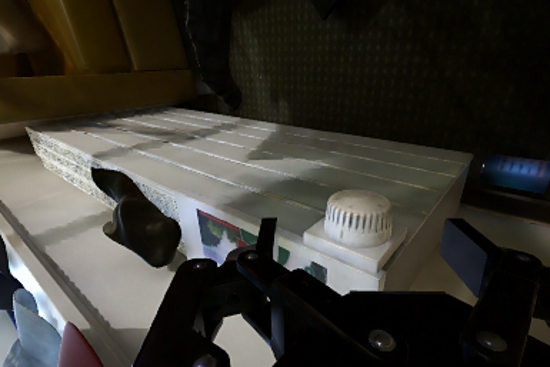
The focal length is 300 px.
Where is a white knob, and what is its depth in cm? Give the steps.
Position in the image: (372, 212)
Opposite edges: (326, 219), (391, 219)
Size in the image = 391 − 326 = 65 px
Physical size ≈ 5.8 cm
Distance from the camera = focal length × physical size / size in the image = 300 × 5.8 / 65 = 26.8 cm
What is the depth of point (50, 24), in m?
0.889
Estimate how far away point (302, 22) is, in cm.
86.8
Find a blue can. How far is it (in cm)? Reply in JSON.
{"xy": [527, 180], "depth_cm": 60.5}
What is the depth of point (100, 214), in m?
0.634
